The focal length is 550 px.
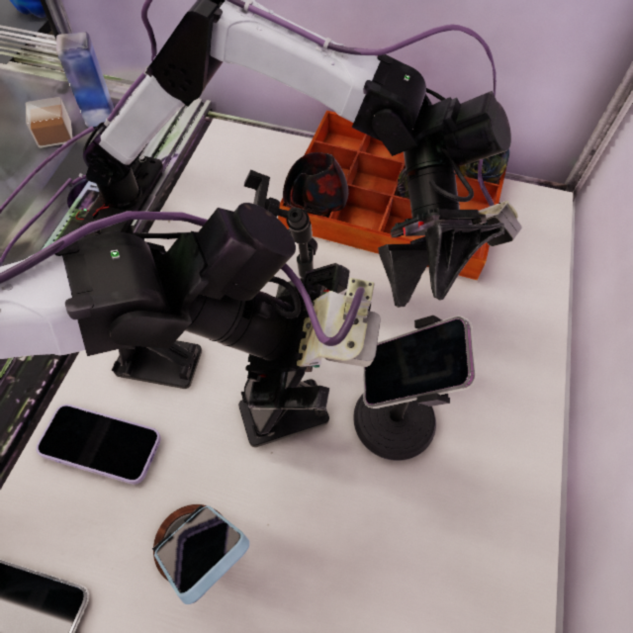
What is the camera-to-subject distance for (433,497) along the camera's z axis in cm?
71.6

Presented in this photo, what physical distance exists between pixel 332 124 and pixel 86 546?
2.682 feet

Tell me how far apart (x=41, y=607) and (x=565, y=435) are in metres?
0.731

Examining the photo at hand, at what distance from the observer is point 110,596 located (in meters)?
0.646

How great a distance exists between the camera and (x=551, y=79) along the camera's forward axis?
0.894 meters

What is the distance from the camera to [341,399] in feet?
2.578

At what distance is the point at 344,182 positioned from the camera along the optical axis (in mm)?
898

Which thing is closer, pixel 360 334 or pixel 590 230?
pixel 360 334

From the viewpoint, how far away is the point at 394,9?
2.865ft

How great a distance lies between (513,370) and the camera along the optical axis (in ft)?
2.679

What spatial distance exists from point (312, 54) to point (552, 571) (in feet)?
2.188

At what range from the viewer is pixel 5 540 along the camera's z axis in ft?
2.218

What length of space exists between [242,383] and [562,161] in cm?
71.2

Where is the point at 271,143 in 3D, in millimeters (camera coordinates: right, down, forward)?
(-87, -333, 1061)

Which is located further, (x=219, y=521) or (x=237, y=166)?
(x=237, y=166)

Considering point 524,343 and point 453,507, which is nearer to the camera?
point 453,507

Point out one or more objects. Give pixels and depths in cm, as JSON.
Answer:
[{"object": "black clamp phone stand", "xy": [301, 220], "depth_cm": 62.8}, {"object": "blue container", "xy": [89, 68], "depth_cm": 96.9}]

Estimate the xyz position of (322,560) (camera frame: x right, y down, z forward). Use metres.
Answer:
(0.008, 0.299, 0.673)
